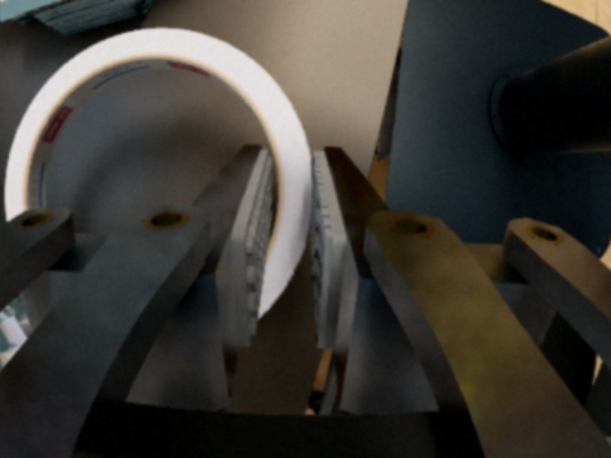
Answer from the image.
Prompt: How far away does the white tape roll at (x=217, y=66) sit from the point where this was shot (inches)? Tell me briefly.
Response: The range from the camera to the white tape roll at (x=217, y=66) is 3.9 in.

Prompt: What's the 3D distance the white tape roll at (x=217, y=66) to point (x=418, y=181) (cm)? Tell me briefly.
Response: The real-world distance between the white tape roll at (x=217, y=66) and point (x=418, y=181) is approximately 60.5 cm.

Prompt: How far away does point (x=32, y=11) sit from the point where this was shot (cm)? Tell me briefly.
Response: The distance from the camera to point (x=32, y=11) is 11.4 cm.

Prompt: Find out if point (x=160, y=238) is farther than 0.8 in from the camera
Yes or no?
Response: yes

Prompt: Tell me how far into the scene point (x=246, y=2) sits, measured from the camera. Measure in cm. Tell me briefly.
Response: The camera sees point (x=246, y=2) at a depth of 14.5 cm.

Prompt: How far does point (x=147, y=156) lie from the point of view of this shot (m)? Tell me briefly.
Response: Measured from the camera, point (x=147, y=156) is 0.151 m away.

